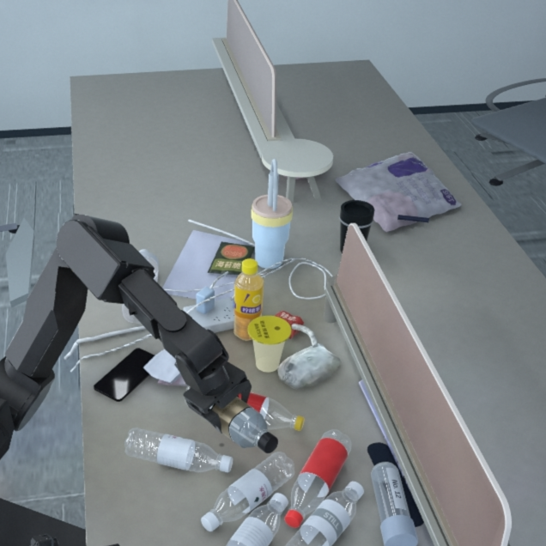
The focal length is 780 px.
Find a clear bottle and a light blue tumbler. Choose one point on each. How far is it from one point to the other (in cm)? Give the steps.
Clear bottle: pixel (330, 463), depth ≈ 147.6 cm
Light blue tumbler: pixel (276, 209), depth ≈ 193.9 cm
Offset in the image plane ≈ 55.2 cm
Depth offset = 193.9 - 147.6 = 46.3 cm
Total distance = √(offset in the image plane² + depth offset²) = √(55.2² + 46.3²) = 72.0 cm
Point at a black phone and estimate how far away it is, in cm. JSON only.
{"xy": [133, 369], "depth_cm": 174.1}
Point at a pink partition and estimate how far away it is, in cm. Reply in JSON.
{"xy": [260, 81], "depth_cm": 244.1}
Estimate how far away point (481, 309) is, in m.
1.929
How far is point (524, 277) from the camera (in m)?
2.032
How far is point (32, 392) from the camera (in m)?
1.541
